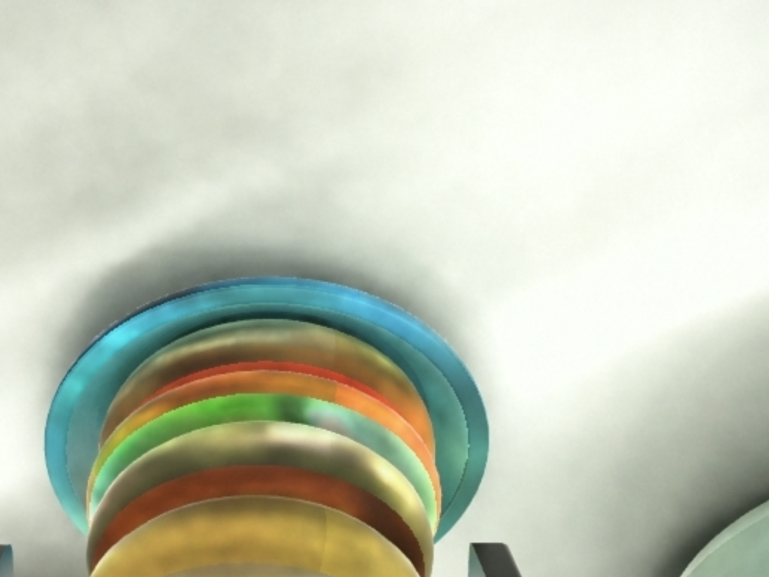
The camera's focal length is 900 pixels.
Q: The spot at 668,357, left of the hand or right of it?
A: right
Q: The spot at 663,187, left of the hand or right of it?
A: right
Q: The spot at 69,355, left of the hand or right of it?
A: left
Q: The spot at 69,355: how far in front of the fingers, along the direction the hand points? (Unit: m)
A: 0.03
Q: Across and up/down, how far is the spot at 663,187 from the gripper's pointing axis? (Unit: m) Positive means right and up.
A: (0.08, 0.07)
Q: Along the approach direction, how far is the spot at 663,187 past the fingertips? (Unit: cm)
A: 1
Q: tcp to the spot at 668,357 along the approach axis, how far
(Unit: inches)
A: 1
